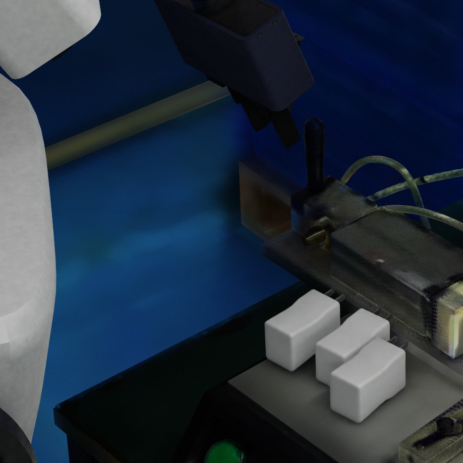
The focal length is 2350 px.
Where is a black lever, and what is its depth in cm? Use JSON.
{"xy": [316, 157], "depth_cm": 214.5}
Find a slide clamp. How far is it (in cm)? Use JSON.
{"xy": [441, 434], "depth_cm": 191.5}
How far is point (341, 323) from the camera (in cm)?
207.4
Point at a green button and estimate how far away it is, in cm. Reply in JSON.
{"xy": [222, 453], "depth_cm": 199.8}
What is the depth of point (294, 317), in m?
2.020
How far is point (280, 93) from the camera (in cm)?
200.2
